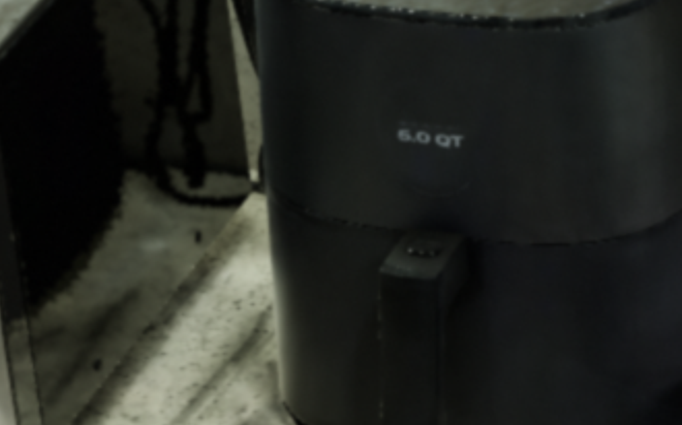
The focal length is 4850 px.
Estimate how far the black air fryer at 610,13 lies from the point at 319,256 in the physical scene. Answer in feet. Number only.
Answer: 0.8
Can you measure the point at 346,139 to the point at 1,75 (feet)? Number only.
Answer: 0.6
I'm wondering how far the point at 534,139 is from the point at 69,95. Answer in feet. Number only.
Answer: 0.9
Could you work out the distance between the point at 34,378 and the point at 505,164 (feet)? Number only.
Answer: 1.0
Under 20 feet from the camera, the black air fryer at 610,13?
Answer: Yes
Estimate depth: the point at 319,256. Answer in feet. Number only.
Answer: 8.8
